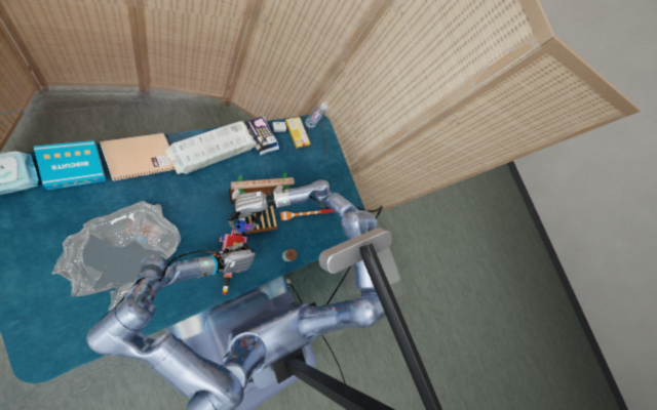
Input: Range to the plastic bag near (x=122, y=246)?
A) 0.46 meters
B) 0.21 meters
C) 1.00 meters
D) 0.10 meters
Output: C
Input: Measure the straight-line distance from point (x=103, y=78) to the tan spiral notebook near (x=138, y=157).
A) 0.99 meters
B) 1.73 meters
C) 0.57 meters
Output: A
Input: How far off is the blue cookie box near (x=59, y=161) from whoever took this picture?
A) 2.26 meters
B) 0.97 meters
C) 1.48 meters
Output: B
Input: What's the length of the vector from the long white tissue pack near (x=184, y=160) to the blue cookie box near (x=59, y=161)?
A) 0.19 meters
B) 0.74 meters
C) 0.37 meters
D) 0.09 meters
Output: C
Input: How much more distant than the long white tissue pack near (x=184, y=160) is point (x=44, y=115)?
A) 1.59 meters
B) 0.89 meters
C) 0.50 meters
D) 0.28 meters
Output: C
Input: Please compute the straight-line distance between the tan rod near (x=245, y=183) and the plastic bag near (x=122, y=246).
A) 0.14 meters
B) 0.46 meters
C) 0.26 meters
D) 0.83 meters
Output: B
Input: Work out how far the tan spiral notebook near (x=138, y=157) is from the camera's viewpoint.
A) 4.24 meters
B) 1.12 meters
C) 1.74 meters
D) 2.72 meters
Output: B
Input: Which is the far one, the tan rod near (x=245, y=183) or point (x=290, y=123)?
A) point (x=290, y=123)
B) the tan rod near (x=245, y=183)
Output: A
